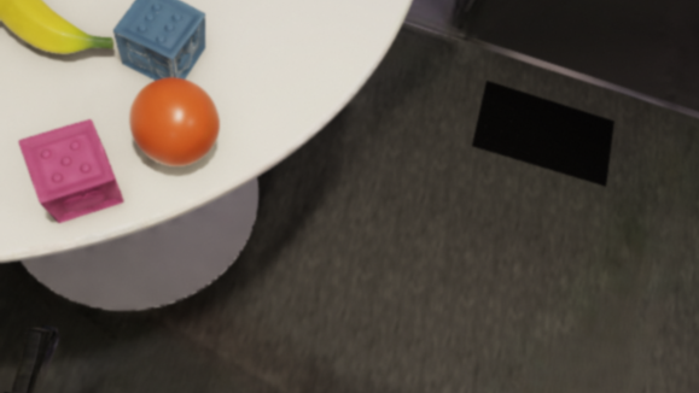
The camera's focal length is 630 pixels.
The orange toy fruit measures 7 centimetres across.
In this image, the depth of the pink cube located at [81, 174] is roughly 48 centimetres.
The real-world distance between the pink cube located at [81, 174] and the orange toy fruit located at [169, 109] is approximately 8 centimetres.
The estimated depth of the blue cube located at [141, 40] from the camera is 53 centimetres.
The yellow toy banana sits 53 centimetres from the camera.
